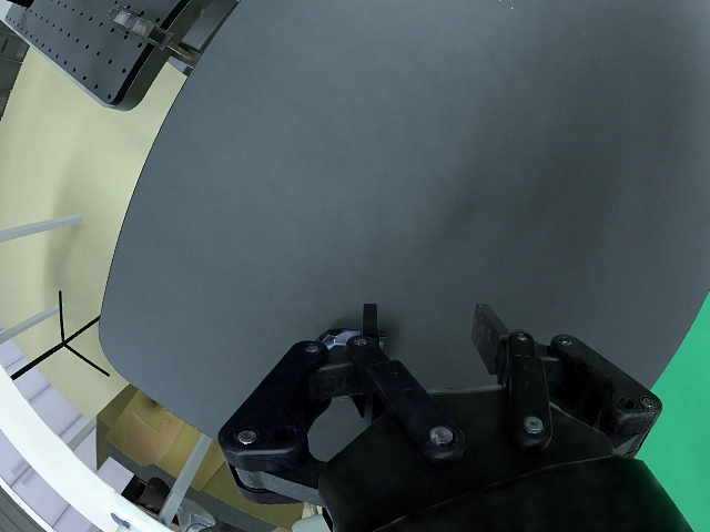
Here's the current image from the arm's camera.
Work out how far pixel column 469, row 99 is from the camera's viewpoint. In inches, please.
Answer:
8.7in
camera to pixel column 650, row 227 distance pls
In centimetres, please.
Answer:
23.8cm
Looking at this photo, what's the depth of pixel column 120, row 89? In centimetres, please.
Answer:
21.5cm
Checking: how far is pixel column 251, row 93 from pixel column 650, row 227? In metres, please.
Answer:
0.425m
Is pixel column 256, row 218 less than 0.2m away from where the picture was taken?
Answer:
no
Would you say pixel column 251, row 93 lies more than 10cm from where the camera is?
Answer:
yes
